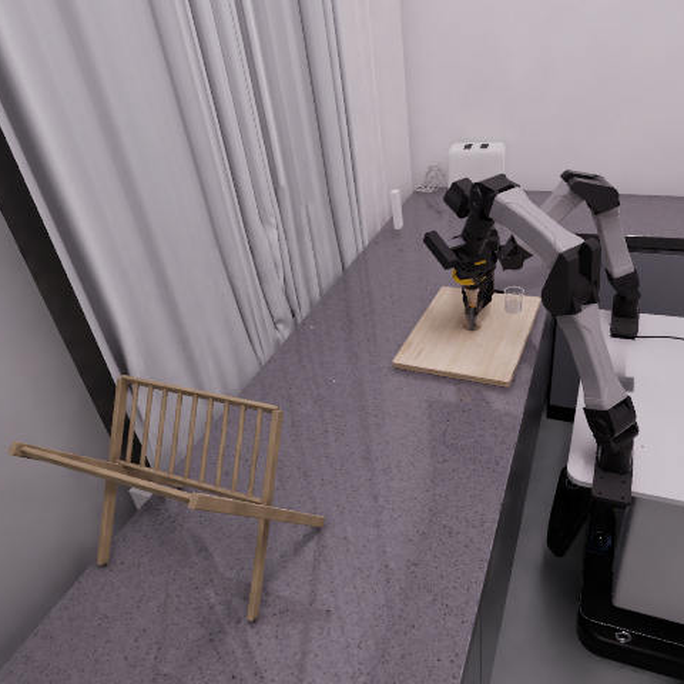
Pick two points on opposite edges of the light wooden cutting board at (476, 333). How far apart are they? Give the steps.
True size ~ 27.6 cm
Edge pixels: (417, 323), (525, 342)
Apparent size = sqrt((525 - 417)**2 + (342 - 323)**2) = 110 px
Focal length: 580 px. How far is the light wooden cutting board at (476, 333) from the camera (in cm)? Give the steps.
Depth = focal length * true size / apparent size = 580 * 27.6 / 110 = 145.5 cm
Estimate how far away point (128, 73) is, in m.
0.943
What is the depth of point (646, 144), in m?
2.002
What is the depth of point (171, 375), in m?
1.126
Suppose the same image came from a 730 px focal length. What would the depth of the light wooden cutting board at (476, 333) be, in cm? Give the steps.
Depth = focal length * true size / apparent size = 730 * 27.6 / 110 = 183.2 cm
